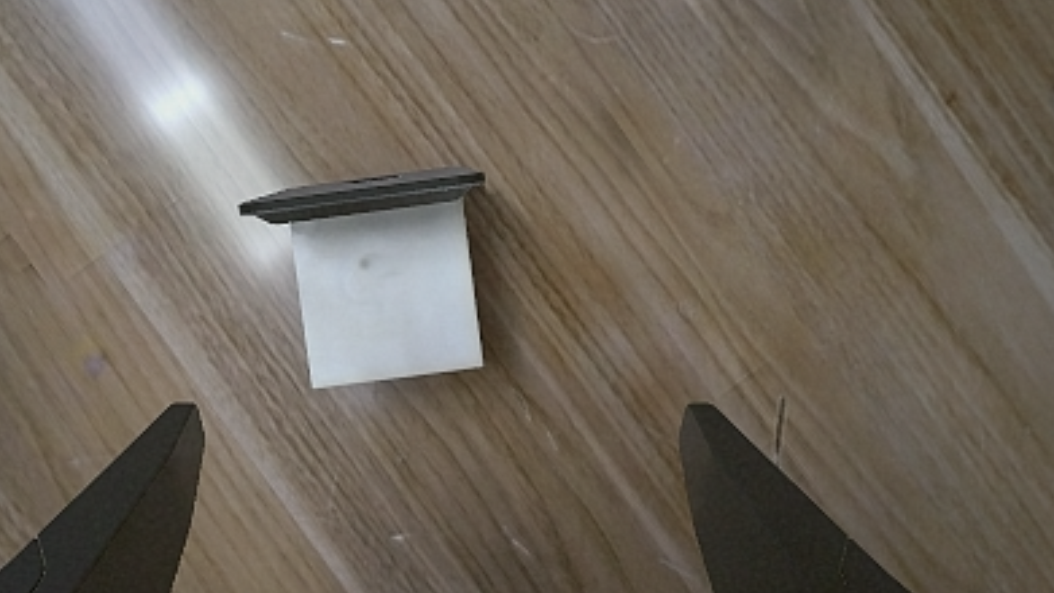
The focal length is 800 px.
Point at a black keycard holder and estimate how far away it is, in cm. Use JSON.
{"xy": [268, 208], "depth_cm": 19.9}
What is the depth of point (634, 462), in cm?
30.4
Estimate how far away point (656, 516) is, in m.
0.30
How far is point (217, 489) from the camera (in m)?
0.30
